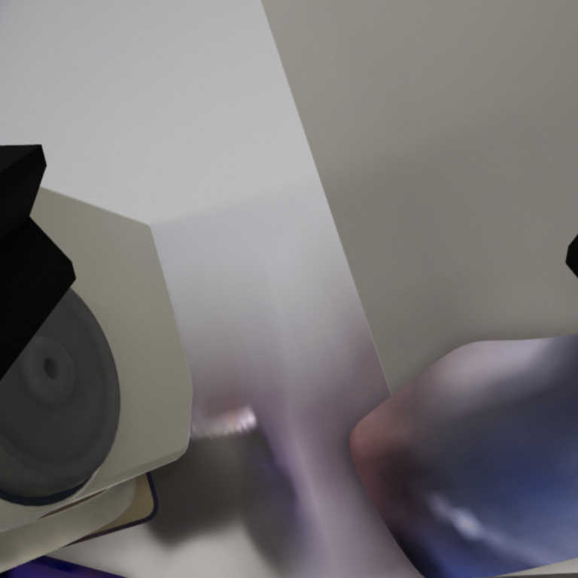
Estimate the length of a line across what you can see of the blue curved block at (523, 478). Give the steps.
True size: about 12.2 cm
Endpoints: (478, 341), (552, 564)
Size in pixels = sqrt((552 - 478)^2 + (564 - 341)^2) = 235 px
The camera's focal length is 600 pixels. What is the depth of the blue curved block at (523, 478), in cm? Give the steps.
Distance = focal length * true size / size in pixels = 600 * 12.2 / 235 = 31.1 cm
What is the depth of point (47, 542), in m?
0.312
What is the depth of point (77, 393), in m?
0.235
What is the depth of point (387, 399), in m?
0.340
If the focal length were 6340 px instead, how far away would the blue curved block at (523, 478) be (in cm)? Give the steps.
Distance = focal length * true size / size in pixels = 6340 * 12.2 / 235 = 329.1 cm
